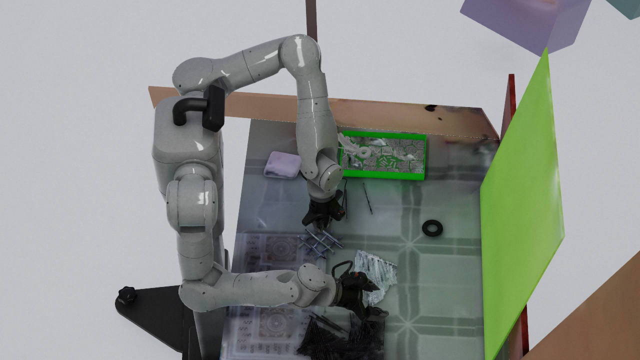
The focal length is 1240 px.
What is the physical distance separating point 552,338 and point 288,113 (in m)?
1.282

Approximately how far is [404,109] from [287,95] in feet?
1.145

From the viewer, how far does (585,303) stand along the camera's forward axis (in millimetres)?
2649

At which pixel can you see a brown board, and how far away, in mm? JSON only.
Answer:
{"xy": [412, 116], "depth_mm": 3663}

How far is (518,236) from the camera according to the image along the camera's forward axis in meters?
3.113

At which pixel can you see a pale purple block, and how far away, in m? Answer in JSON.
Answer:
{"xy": [274, 169], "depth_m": 3.652}

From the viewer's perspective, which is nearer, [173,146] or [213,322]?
[173,146]

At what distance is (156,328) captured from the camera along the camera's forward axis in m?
4.143

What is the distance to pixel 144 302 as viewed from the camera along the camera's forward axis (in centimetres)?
420.9

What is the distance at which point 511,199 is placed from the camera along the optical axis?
3.237 m

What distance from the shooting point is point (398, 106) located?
361.7cm

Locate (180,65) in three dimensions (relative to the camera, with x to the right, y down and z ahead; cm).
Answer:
(-37.0, -30.4, 328.5)

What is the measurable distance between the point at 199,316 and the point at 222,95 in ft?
2.893

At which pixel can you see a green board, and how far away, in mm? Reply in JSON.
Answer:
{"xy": [521, 166], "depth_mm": 3185}

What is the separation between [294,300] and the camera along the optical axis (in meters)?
3.026

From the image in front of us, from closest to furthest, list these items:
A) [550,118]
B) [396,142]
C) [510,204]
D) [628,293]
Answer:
[628,293] < [550,118] < [510,204] < [396,142]

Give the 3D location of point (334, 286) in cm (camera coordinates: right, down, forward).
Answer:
(3.7, 26.6, 307.6)

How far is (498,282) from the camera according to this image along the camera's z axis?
3.230m

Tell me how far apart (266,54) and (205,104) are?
28.0cm

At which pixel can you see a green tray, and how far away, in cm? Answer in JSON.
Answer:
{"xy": [392, 135], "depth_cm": 371.6}

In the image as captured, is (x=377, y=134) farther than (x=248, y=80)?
Yes
